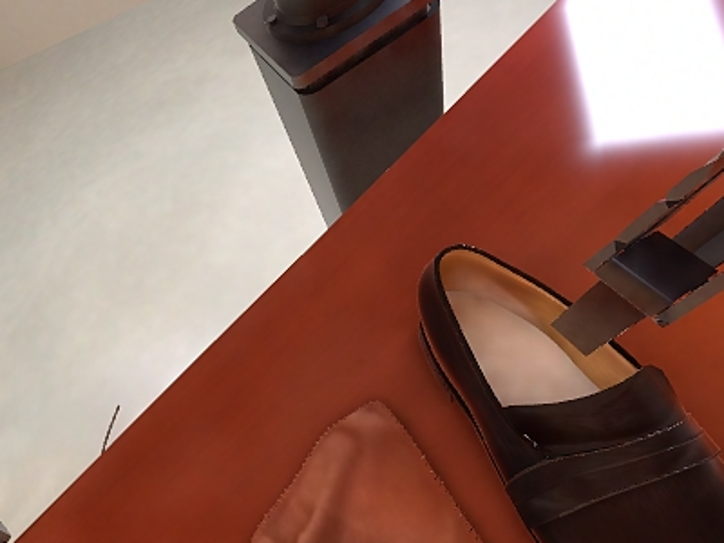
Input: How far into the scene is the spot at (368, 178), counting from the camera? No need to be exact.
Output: 57 cm.
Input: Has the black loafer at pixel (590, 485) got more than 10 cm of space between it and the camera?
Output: Yes.
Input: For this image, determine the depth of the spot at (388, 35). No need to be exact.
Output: 45 cm.
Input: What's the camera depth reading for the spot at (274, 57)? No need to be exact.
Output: 43 cm.
